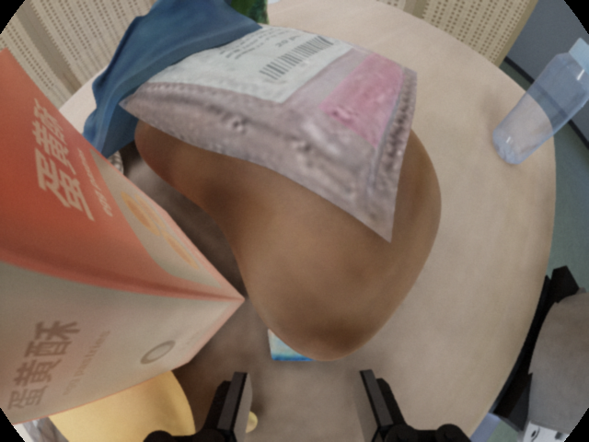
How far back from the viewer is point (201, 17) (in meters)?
0.104

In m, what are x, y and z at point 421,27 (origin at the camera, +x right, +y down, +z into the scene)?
(0.237, -0.363, 0.301)

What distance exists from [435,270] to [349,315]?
0.109 m

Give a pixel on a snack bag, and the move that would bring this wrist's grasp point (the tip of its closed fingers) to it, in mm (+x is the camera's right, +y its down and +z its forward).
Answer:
[284, 126], offset (-8, -117, -17)

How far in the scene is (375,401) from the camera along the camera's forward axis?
3.03 inches

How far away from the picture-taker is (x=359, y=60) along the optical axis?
0.321 ft

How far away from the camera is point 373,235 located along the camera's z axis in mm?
91

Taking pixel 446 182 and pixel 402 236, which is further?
pixel 446 182

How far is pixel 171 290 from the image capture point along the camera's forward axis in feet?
0.188

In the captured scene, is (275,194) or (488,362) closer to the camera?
(275,194)

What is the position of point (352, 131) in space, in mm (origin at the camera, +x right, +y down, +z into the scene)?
(22, -34, 84)

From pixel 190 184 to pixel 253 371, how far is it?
123 millimetres

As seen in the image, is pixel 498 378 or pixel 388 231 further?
pixel 498 378

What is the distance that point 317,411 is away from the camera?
126 mm

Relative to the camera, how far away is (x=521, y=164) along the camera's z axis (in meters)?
0.197

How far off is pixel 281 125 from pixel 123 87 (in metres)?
0.104

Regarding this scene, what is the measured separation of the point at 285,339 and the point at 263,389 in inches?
2.74

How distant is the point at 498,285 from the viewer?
0.151 m

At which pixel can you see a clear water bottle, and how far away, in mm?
[511,133], 166 mm
